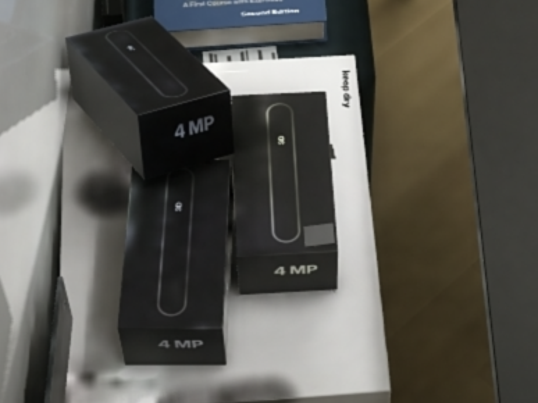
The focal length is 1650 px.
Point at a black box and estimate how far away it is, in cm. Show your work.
Location: (170, 331)
Edges: (123, 260), (230, 264)
Apparent span = sqrt((230 - 123)^2 + (264 - 260)^2) = 107 px
Real span ≈ 10.5 cm
Depth = focal length * real span / apparent span = 1650 * 10.5 / 107 = 161.9 cm
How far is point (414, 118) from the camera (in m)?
2.51
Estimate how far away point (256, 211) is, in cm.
165.9
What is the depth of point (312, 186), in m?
1.68
